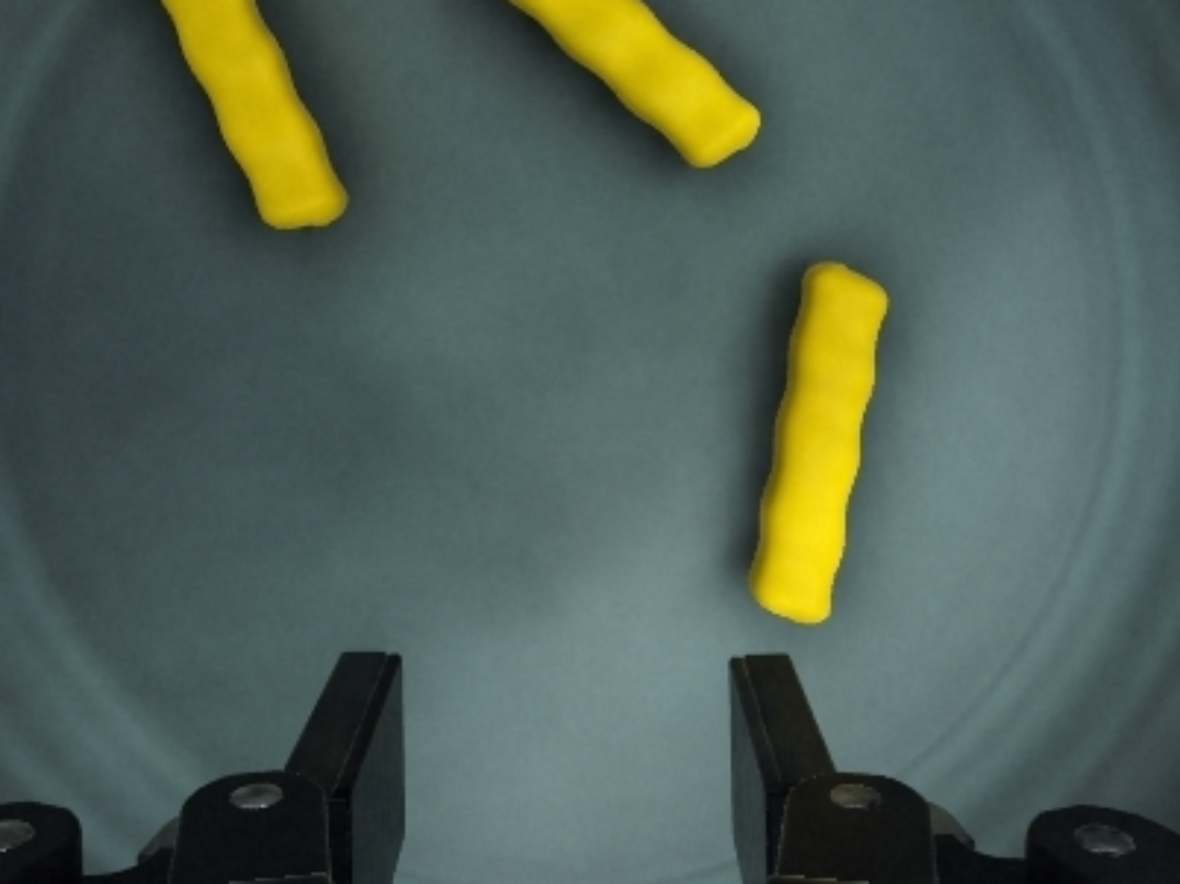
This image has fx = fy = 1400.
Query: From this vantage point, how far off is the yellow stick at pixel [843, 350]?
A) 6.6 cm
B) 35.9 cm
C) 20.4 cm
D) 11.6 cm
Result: C)
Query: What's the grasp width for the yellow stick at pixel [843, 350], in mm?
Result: 13 mm.
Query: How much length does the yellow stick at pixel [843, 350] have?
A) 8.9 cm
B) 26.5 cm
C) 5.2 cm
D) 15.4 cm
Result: C)
